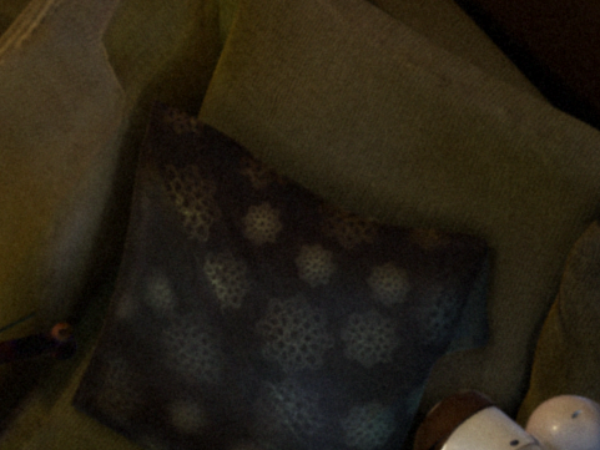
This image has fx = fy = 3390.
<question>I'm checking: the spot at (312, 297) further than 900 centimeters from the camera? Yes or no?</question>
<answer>No.</answer>
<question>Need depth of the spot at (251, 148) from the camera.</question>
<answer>The camera is 460 centimeters from the spot at (251, 148).</answer>
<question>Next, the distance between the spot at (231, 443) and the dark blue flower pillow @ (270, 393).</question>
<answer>Straight line: 10 centimeters.</answer>
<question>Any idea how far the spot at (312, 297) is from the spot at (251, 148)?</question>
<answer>About 26 centimeters, straight-line.</answer>
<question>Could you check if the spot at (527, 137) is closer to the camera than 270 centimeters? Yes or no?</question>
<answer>No.</answer>
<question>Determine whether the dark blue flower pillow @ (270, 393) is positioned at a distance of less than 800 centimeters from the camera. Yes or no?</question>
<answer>Yes.</answer>
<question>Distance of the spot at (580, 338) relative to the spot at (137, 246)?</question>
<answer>That's roughly 62 centimeters.</answer>
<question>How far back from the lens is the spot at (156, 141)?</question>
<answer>I'd estimate 454 centimeters.</answer>
